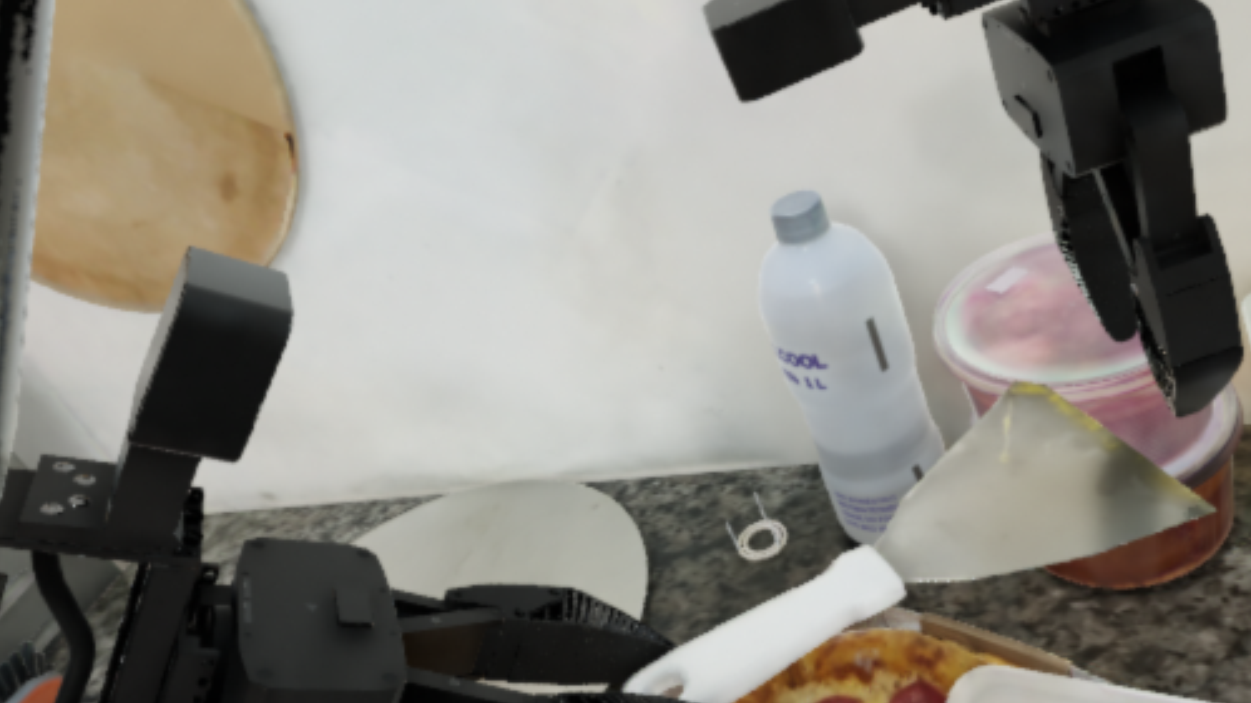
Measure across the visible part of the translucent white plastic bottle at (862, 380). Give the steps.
Physical size ≈ 7.2 cm
Edges: (799, 402), (913, 364)
Size in the image = √((913 − 799)² + (402 − 364)²) = 120 px
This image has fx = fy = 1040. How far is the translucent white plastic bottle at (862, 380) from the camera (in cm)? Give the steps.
Distance from the camera = focal length × physical size / size in the image = 1040 × 7.2 / 120 = 62.4 cm
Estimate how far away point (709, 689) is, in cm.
39.1
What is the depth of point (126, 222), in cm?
80.6
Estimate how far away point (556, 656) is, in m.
0.396
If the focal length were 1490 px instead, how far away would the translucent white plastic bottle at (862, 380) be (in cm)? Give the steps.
Distance from the camera = focal length × physical size / size in the image = 1490 × 7.2 / 120 = 89.4 cm
